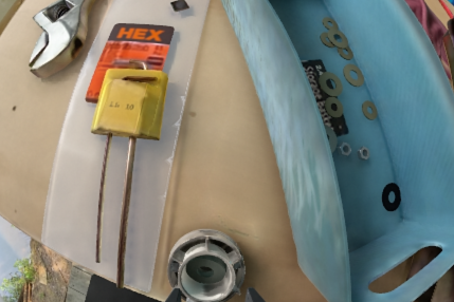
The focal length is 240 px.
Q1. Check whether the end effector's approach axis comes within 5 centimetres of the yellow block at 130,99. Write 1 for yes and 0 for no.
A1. 0

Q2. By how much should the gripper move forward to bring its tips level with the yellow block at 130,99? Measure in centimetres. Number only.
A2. 6.8

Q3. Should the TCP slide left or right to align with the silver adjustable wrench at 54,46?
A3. left

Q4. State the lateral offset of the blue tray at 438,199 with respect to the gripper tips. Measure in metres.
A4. 0.169 to the right

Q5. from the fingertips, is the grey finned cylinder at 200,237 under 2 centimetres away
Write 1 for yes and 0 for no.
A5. 0

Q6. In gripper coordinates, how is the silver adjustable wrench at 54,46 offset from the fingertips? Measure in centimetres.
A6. 13.4 to the left, 14.6 up, 9.5 forward

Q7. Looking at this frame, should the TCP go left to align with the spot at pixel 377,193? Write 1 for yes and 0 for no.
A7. 0

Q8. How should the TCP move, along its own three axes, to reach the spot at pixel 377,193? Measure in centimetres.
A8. 13.5 to the right, 2.8 up, 5.7 forward

